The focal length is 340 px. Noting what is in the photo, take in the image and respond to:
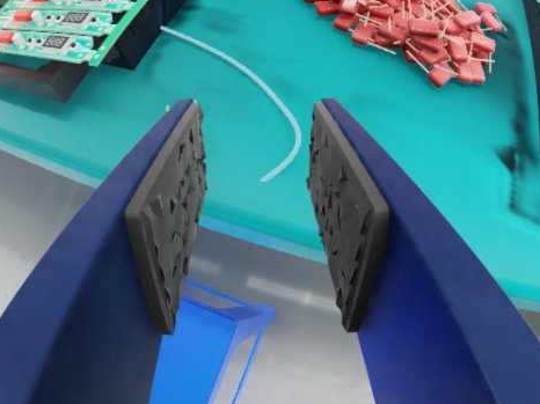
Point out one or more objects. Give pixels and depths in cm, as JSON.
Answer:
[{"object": "red capacitor", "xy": [394, 35], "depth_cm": 15.2}]

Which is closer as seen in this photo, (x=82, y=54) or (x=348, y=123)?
(x=348, y=123)

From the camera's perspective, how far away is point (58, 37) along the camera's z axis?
0.412 ft

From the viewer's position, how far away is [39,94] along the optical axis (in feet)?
0.463

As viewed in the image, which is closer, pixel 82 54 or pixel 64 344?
pixel 64 344

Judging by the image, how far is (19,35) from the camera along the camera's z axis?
0.126m

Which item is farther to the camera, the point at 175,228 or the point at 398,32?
the point at 398,32

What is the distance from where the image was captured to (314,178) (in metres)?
0.083

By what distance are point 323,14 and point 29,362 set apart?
7.68 inches

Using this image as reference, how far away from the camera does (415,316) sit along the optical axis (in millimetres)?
33

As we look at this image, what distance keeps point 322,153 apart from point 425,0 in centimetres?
16.3

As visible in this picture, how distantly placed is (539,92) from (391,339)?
20.6 centimetres

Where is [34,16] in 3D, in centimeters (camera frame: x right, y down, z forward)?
(-12.6, -9.5, 13.1)

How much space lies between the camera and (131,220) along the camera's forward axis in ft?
0.131

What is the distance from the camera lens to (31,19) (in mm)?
135

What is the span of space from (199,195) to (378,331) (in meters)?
0.054

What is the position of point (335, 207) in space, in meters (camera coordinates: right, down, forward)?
(0.012, 0.001, 0.061)

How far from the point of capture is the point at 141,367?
4.2 cm
